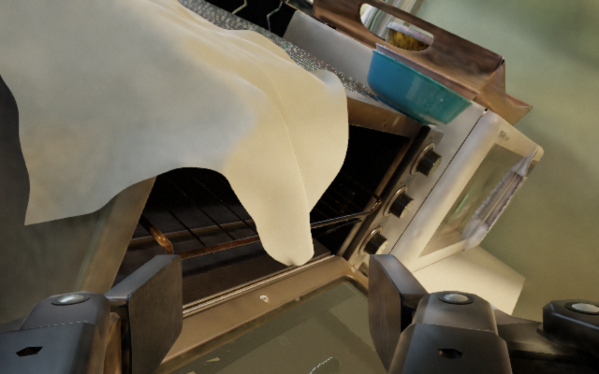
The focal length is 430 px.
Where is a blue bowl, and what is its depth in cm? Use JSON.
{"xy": [412, 93], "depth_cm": 39.8}
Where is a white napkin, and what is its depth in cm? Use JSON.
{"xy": [224, 103], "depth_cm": 15.9}
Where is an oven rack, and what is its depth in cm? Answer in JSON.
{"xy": [156, 236], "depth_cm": 21.6}
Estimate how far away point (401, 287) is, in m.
0.09
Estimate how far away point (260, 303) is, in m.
0.36
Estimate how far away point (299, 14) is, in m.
0.74
